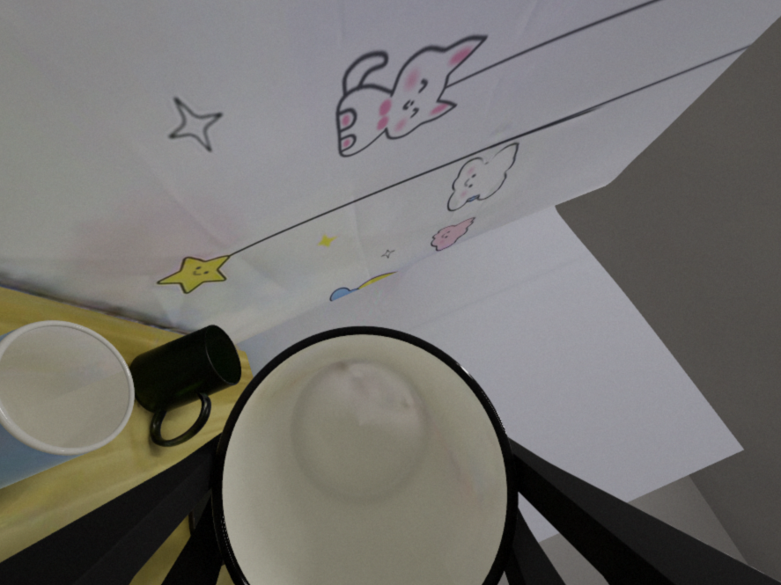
1. hmm, the black mug at pixel (156, 389)... left of my hand or right? Answer in a sentence.
For the black mug at pixel (156, 389), it's left.
2. What is the depth gap between the gripper fingertips and the black mug at pixel (156, 389), along the approach direction only in cm? Answer in a sentence.
That'd be 17.3 cm.
